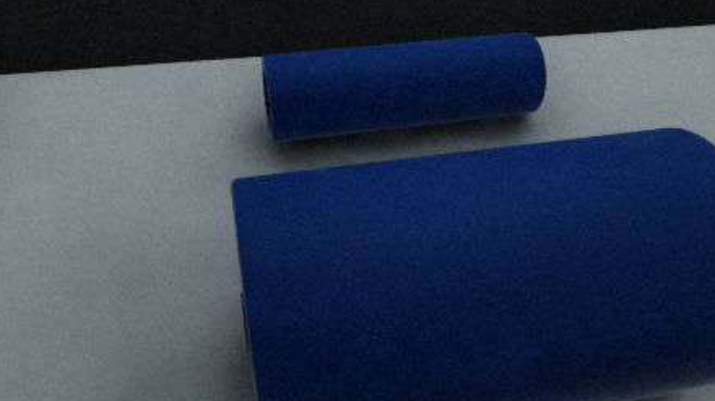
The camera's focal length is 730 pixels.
Operator: As seen in the photo, which lies farther from the camera: the thin blue rod at (473,85) or the large blue cylinder at (446,327)?
Robot: The thin blue rod.
Operator: How much distance separates the camera from pixel (608,344), in millimeters?
Robot: 77 millimetres.
Operator: For pixel (228,294) and pixel (389,210), which is farther from the camera?
Robot: Pixel (228,294).
Operator: Looking at this photo, what's the depth of pixel (671,64), in millimeters?
Robot: 152 millimetres.
Operator: how far away is pixel (452,127) from the camera in this shot
(Unit: millimeters)
Robot: 136 millimetres.
Operator: Please report the distance between the lens and pixel (710,203). (Unit: millimeters)
Robot: 80 millimetres.
Operator: The thin blue rod at (473,85) to pixel (608,344), how far, in millimeters?
Robot: 61 millimetres.
Operator: Quick check: how far is pixel (447,218) from the large blue cylinder at (446,327), in millimeters?
Robot: 11 millimetres.
